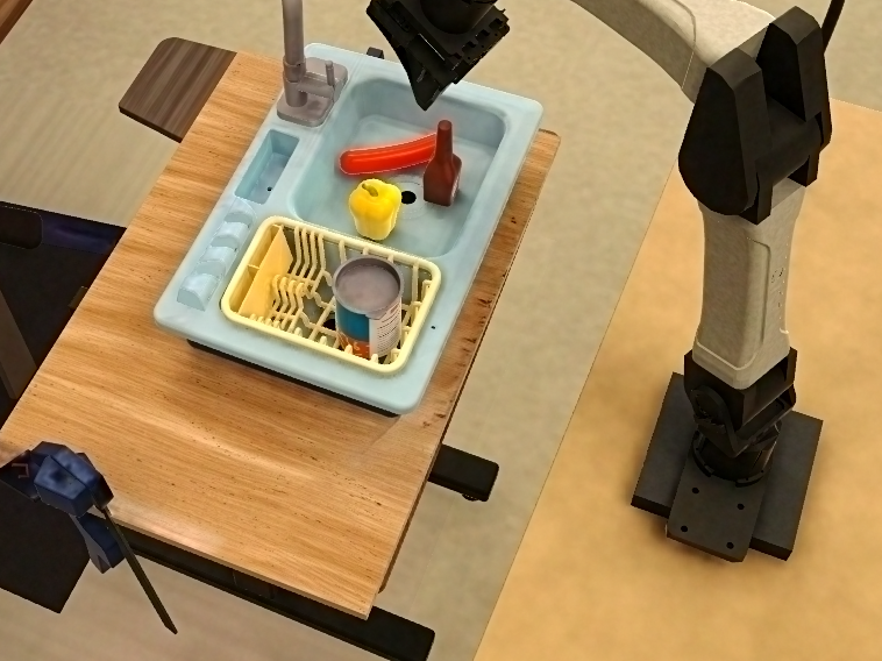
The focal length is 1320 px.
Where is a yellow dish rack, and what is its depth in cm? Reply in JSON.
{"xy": [269, 277], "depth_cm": 128.0}
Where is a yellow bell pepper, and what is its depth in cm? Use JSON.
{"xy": [375, 213], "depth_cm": 130.2}
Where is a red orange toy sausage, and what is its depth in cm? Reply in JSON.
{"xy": [351, 162], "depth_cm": 138.0}
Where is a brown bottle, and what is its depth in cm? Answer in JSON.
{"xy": [439, 187], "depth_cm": 134.5}
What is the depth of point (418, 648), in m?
1.765
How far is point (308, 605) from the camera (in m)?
1.812
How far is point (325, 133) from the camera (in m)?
1.371
